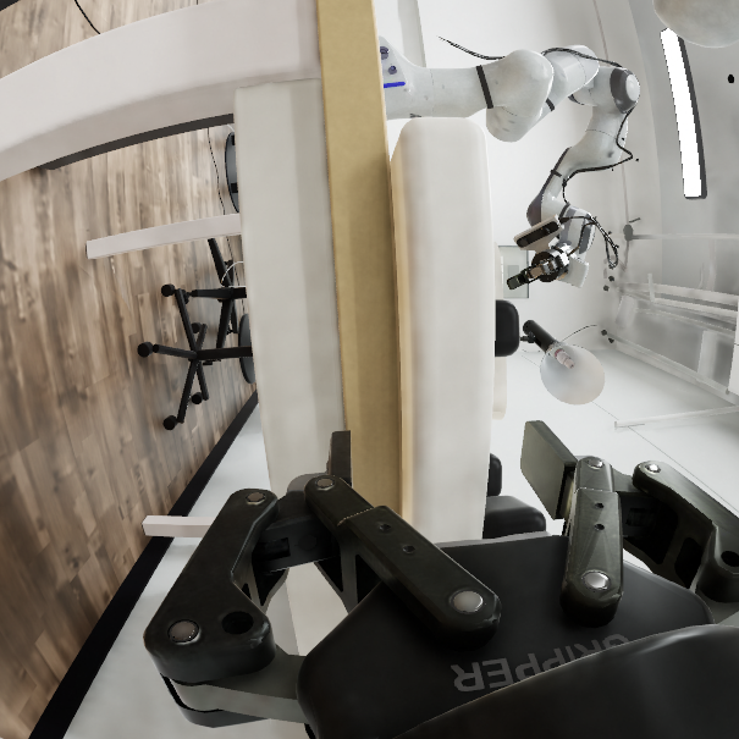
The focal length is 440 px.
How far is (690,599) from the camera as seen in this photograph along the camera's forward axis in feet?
0.210

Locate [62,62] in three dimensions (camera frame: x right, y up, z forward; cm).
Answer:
(-15.9, 17.1, 15.7)

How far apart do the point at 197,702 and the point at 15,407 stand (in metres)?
0.991

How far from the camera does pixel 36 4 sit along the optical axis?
0.616 metres

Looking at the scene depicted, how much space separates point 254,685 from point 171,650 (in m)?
0.016

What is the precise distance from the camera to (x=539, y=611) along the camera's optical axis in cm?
6.9

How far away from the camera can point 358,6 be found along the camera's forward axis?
14.6 centimetres

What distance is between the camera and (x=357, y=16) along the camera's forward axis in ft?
0.483

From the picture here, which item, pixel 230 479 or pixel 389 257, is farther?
pixel 230 479

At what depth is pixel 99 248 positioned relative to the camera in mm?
1032

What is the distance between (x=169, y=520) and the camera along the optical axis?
1267mm

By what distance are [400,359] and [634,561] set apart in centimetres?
134.4

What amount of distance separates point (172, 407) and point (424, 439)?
1.666 meters

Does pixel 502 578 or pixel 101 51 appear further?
pixel 101 51

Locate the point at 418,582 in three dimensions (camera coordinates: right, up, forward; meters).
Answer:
(0.009, -0.037, 0.072)

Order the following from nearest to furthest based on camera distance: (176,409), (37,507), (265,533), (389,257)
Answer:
(265,533) → (389,257) → (37,507) → (176,409)

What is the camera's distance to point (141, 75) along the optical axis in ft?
0.538
